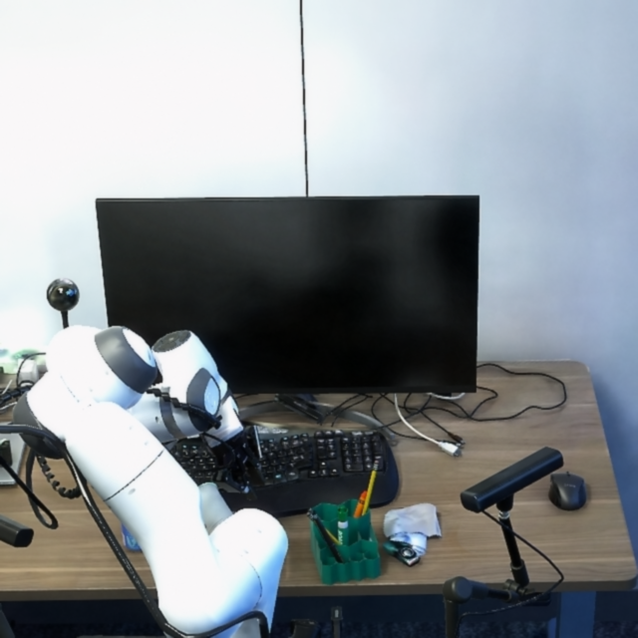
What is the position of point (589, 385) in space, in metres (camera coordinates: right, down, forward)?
(0.560, 0.137, 3.474)

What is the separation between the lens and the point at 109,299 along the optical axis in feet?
10.55

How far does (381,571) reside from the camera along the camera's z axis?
9.704 feet

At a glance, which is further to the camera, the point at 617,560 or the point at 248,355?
the point at 248,355

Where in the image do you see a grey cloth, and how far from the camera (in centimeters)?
(406, 524), 306.0 centimeters

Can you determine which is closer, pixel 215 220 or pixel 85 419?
pixel 85 419

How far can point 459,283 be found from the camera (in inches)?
124.82

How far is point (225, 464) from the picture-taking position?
2.86 m

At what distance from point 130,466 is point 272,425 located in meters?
1.05

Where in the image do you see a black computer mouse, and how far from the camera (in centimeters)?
[570, 494], 309.2 centimeters

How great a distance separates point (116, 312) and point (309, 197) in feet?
1.46

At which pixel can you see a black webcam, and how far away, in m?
(63, 299), 3.200 m

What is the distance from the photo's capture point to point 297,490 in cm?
312.8

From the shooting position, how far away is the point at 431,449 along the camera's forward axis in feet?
10.78

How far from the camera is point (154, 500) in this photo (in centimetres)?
223.9

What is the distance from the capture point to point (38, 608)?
3.98 meters

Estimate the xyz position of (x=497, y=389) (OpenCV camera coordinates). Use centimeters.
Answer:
(37.0, 14.5, 347.0)

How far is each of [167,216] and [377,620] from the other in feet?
4.29

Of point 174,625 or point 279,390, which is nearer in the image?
point 174,625

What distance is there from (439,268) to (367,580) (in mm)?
611
